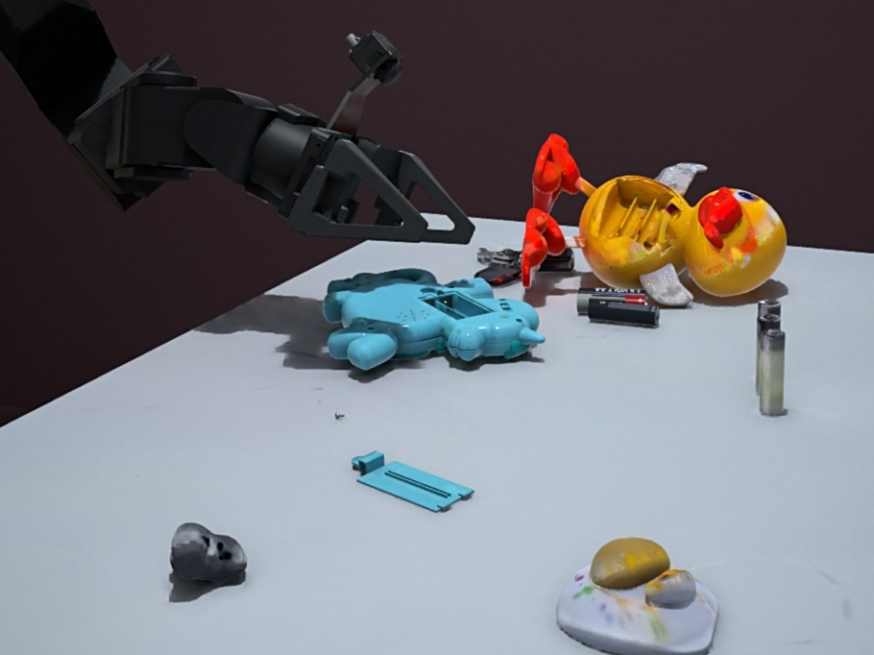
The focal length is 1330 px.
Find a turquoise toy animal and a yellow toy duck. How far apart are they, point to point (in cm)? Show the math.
Turquoise toy animal: pixel (400, 306), depth ≈ 92.7 cm
Yellow toy duck: pixel (619, 225), depth ≈ 100.5 cm
Difference across the image ≈ 17.6 cm
Depth difference = 100.5 - 92.7 = 7.8 cm
Distance = sqrt(difference across the image^2 + depth difference^2) = sqrt(17.6^2 + 7.8^2) = 19.3 cm
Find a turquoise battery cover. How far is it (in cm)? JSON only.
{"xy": [391, 481], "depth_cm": 71.9}
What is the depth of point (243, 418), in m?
0.819
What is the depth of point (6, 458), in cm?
78.0
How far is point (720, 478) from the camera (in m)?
0.705
